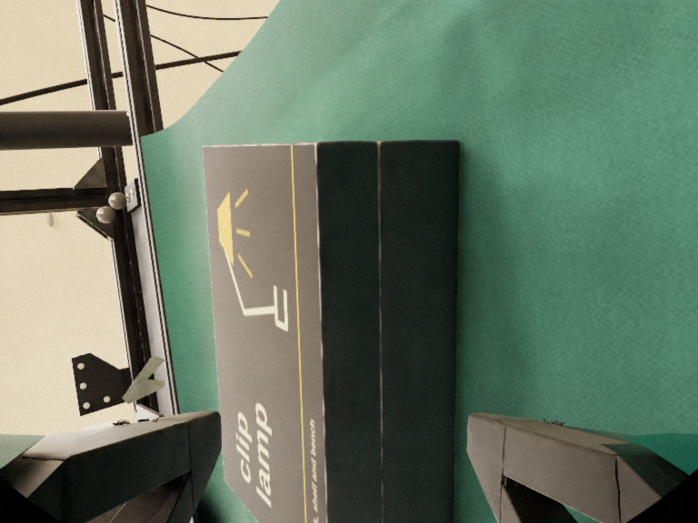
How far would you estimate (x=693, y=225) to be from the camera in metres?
0.129

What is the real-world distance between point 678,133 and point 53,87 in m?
0.625

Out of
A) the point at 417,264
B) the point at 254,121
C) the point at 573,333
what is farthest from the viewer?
the point at 254,121

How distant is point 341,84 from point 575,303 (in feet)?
0.432

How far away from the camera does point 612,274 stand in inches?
5.78

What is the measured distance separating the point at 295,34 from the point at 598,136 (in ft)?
0.535

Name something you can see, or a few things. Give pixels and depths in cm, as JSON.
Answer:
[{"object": "black box", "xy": [326, 386], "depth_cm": 17.3}]

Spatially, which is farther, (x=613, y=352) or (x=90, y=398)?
(x=90, y=398)

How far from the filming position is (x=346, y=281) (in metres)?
0.171

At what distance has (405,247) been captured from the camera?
180 millimetres

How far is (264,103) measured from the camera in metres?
0.303

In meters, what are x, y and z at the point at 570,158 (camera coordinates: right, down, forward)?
(0.056, -0.026, 0.153)

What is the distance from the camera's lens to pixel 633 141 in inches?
5.43

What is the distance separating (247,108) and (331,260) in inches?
7.10

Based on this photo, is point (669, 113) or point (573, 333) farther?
point (573, 333)

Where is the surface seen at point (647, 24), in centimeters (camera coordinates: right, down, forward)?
(6.5, -5.2, 13.2)

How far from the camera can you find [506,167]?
171mm

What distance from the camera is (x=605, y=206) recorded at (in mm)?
146
